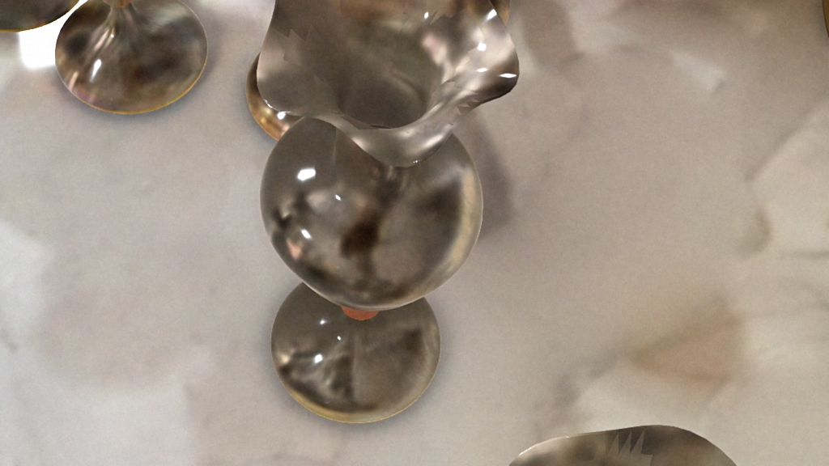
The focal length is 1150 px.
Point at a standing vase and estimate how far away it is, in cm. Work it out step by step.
Location: (386, 88)
Opposite edges: (260, 211), (482, 211)
Size in the image = 482 - 260 = 222 px
Real size ≈ 8.4 cm
Depth = focal length * real size / size in the image = 1150 * 8.4 / 222 = 43.5 cm
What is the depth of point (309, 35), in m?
0.367
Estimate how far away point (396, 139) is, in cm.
35.3
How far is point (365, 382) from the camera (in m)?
0.545
